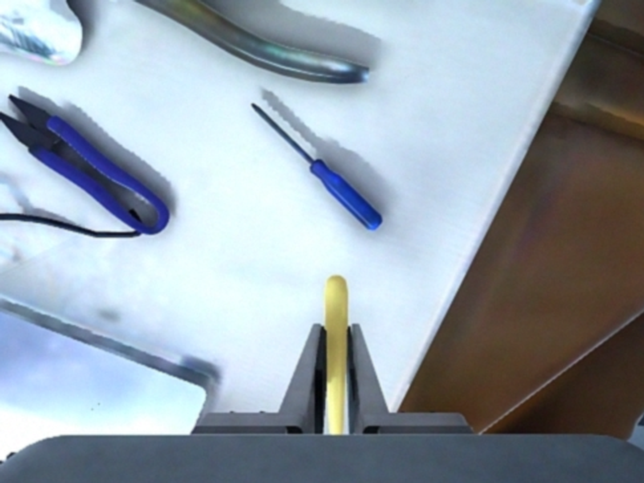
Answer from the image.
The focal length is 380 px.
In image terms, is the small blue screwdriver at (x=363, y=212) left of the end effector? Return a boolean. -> false
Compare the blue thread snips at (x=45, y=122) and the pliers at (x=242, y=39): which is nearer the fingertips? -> the pliers
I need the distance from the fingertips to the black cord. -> 7.6 inches
